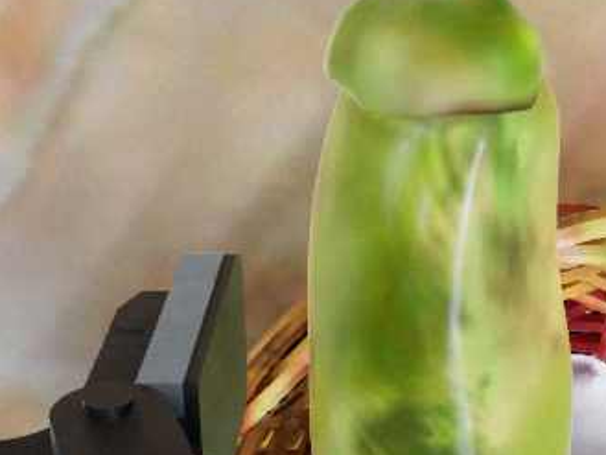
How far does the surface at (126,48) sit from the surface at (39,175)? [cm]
Roughly 2.9 cm in a straight line.
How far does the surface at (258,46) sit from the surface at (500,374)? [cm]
Roughly 8.6 cm in a straight line.
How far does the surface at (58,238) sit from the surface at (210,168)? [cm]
Roughly 3.1 cm in a straight line.
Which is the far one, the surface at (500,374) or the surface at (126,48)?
The surface at (126,48) is the more distant one.
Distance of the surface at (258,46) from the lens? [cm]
Somewhere near 28.6 cm.
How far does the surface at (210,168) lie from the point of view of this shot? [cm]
Maybe 29.5 cm.
